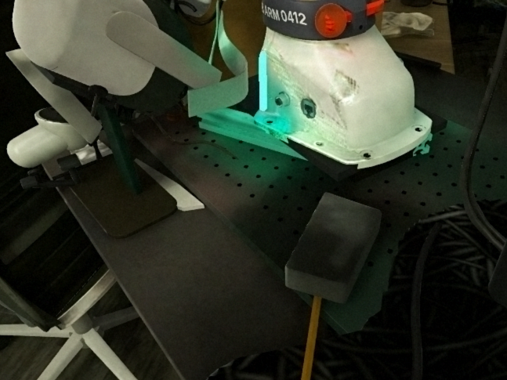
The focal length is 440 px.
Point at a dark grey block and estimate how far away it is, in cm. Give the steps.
Location: (337, 266)
Endpoints: (302, 234), (364, 263)
Size in pixels = sqrt((364 - 302)**2 + (263 - 234)**2) = 68 px
Physical size ~ 5.9 cm
Distance = focal length * physical size / size in pixels = 440 * 5.9 / 68 = 38.2 cm
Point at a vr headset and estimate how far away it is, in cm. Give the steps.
Location: (118, 59)
Endpoints: (28, 58), (246, 58)
Size in pixels = 246 - 28 = 218 px
Physical size ~ 20.0 cm
Distance = focal length * physical size / size in pixels = 440 * 20.0 / 218 = 40.4 cm
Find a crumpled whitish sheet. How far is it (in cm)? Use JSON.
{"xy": [392, 27], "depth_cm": 125.3}
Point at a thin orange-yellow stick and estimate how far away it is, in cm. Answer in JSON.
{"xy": [306, 360], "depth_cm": 32.1}
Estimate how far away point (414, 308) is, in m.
0.346
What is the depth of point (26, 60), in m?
0.435
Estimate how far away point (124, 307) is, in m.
1.474
